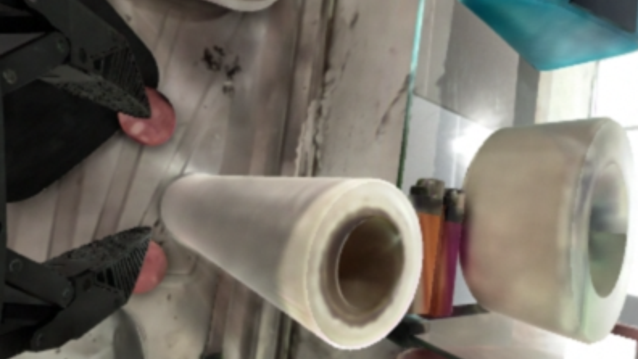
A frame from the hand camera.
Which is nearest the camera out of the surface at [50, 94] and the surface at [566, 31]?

surface at [50, 94]

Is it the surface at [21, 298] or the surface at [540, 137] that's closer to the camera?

surface at [21, 298]

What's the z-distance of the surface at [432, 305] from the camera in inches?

7.8

